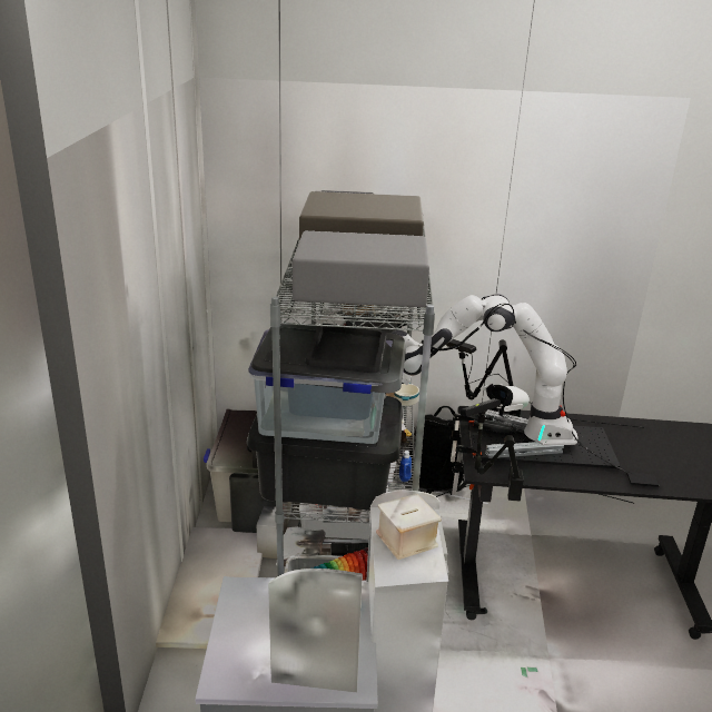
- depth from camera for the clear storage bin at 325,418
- 270 cm
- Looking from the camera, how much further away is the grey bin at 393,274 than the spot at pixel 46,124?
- 61 cm
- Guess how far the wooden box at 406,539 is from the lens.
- 249 cm
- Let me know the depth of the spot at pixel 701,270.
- 386 cm
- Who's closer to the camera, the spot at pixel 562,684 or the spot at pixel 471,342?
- The spot at pixel 562,684
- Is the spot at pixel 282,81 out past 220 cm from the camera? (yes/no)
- Yes
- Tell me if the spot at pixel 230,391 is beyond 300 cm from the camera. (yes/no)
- Yes
